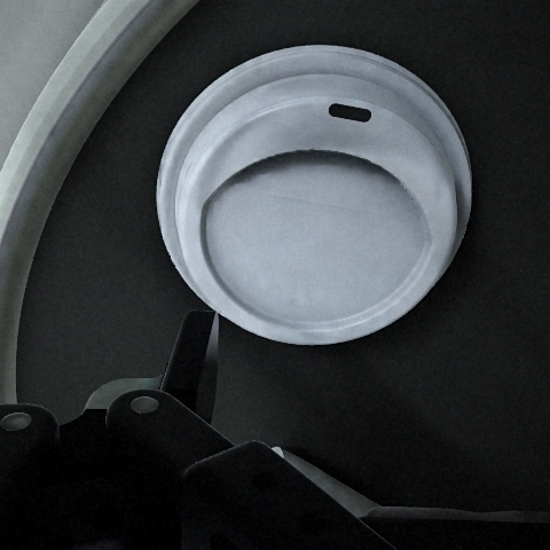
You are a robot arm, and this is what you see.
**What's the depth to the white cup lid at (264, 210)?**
The depth is 190 millimeters.

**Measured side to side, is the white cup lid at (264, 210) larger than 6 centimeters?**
Yes

